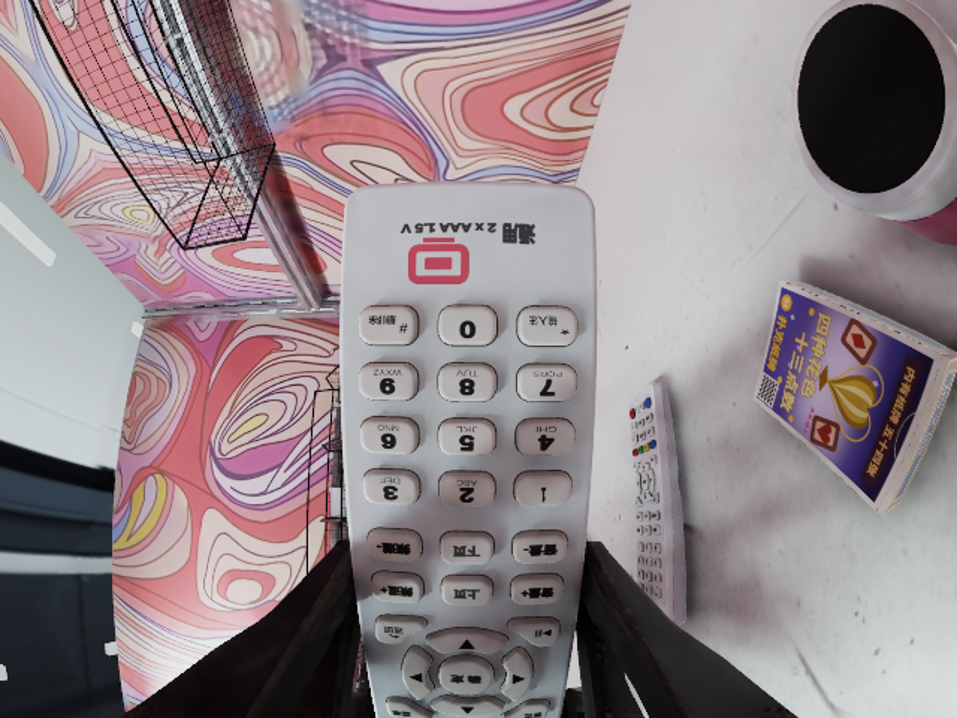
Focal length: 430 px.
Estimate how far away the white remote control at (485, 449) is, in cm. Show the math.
Actual size ≈ 4.8 cm
Opposite edges: (342, 449), (593, 449)
Apparent size = 593 − 342 = 251 px
Depth = focal length × actual size / apparent size = 430 × 4.8 / 251 = 8.2 cm
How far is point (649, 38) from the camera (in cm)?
26.0
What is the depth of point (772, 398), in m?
0.16
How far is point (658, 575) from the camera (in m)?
0.24
